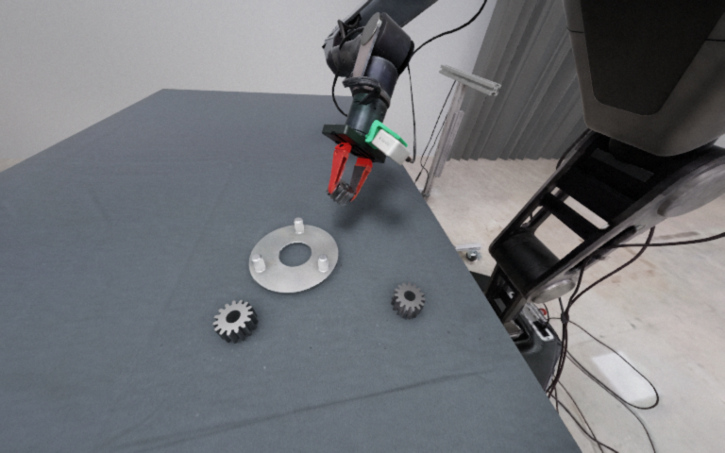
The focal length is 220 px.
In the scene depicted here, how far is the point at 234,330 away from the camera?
244mm

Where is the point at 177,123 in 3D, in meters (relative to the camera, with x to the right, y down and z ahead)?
(-0.603, -0.336, 0.710)

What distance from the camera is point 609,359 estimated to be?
1.14 m

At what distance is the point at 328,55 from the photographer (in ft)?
1.55

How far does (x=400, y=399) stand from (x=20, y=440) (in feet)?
1.12

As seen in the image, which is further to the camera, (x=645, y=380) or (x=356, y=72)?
(x=645, y=380)

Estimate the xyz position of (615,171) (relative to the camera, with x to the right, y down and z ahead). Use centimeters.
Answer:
(46.5, -10.2, 40.3)

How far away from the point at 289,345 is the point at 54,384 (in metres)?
0.23

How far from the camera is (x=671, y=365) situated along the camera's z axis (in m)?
1.14

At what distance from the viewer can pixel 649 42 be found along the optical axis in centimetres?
24.3

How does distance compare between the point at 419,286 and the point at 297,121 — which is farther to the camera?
the point at 297,121

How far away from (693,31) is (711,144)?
0.24 meters

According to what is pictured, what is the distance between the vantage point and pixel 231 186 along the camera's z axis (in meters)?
0.48

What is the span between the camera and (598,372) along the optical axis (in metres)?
1.09

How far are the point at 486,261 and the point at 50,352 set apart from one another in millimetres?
1806

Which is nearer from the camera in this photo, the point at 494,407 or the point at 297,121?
the point at 494,407

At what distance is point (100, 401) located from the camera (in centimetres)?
21.2
